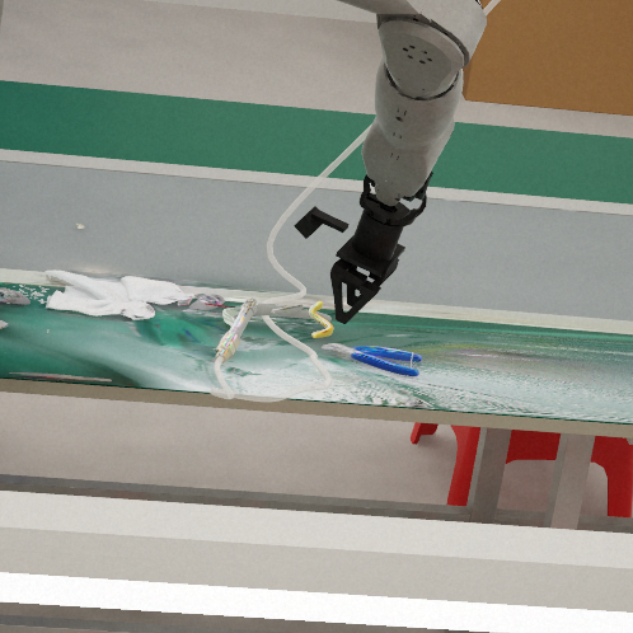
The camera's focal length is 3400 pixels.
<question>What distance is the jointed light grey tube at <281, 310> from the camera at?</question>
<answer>15.1 feet</answer>
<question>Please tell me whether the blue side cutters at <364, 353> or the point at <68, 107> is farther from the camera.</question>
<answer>the point at <68, 107></answer>
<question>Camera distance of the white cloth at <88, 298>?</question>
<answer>15.1 feet</answer>
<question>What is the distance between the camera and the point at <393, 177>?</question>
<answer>14.1 feet</answer>
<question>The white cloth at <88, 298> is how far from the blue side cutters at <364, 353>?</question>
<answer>1.3 feet</answer>
